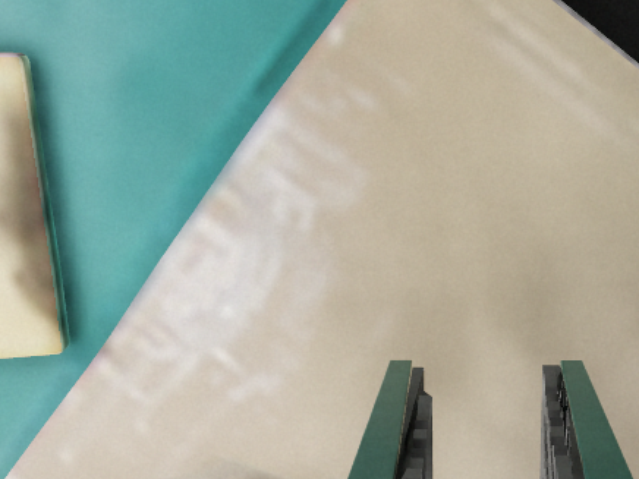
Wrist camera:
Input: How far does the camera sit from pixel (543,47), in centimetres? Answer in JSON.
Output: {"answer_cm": 17.7}
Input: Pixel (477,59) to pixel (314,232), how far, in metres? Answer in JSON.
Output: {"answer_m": 0.048}
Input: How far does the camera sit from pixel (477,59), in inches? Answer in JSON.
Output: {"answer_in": 7.1}
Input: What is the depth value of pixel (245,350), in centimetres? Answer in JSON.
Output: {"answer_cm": 20.2}
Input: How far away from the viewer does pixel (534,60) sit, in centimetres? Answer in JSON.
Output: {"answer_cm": 17.8}
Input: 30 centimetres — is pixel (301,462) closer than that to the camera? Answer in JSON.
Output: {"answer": true}
